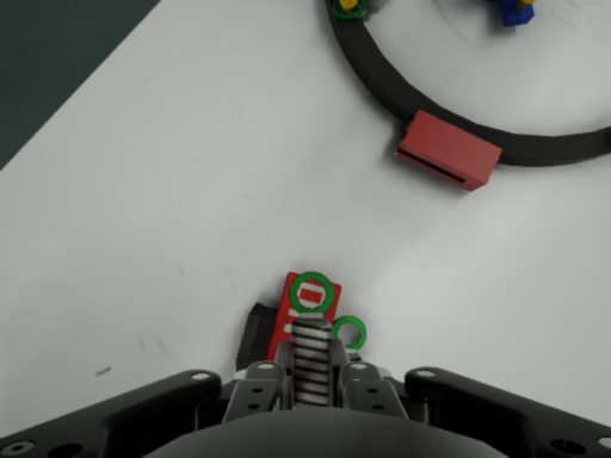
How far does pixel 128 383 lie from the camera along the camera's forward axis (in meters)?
0.222

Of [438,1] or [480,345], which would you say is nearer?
[480,345]

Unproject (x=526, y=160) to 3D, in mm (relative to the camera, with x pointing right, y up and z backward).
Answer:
(113, 35, -222)

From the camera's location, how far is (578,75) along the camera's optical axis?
24.0 centimetres

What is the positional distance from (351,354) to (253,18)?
190 mm

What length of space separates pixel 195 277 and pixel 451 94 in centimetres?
17.1

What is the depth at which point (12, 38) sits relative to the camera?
1.027 meters

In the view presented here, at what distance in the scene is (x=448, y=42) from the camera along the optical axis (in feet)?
0.794

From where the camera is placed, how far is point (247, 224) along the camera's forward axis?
9.08 inches

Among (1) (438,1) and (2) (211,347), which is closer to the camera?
(2) (211,347)

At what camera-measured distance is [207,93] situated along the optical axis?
0.239 meters

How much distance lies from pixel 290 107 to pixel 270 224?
6.5 cm

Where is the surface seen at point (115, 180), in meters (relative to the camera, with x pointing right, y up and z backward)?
(-0.102, 0.026, -0.233)

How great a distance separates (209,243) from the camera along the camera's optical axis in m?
0.229

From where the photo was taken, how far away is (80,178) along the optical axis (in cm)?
23.3

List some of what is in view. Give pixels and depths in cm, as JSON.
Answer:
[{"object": "ring", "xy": [434, 152], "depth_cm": 21.4}, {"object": "spring", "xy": [312, 389], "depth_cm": 16.3}]

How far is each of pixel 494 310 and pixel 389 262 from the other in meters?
0.060

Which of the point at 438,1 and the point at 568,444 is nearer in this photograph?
the point at 568,444
